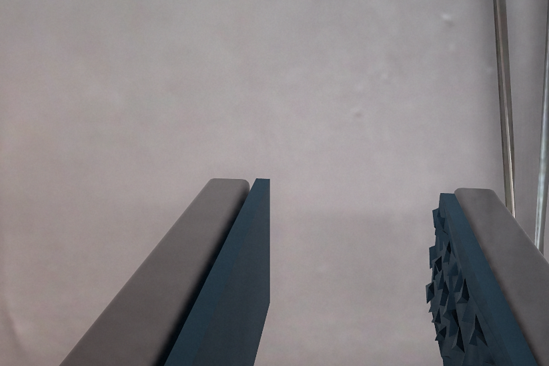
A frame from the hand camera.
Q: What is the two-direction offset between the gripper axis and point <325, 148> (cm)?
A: 0.5 cm to the left, 0.4 cm up
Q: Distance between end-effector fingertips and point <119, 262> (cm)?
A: 7.2 cm
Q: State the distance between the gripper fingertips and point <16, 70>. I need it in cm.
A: 8.4 cm
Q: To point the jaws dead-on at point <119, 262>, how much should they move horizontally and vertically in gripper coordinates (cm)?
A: 5.2 cm to the left, 2.3 cm down
